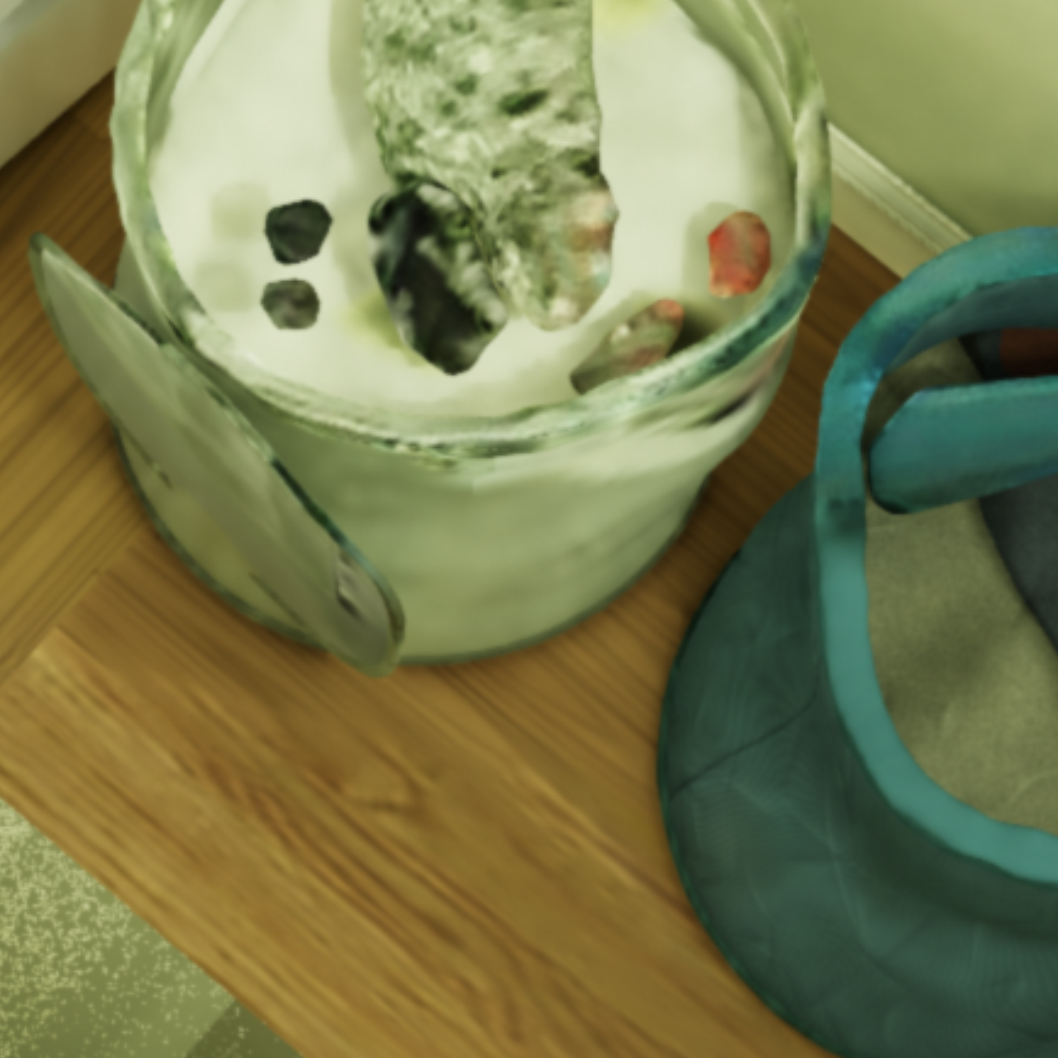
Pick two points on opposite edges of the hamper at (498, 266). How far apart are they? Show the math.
Actual span ≈ 49.3 cm
Edges: (139, 11), (743, 440)
Apparent span = √((743 − 139)² + (440 − 11)²) = 741 px
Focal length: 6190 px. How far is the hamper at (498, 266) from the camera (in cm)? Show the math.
Distance = focal length × actual span ÷ apparent span = 6190 × 49.3 ÷ 741 = 411.8 cm
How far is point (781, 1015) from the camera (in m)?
4.180
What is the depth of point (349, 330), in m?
4.011
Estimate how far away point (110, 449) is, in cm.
431.5
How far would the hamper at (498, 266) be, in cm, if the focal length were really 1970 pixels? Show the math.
Distance = focal length × actual span ÷ apparent span = 1970 × 49.3 ÷ 741 = 131.1 cm
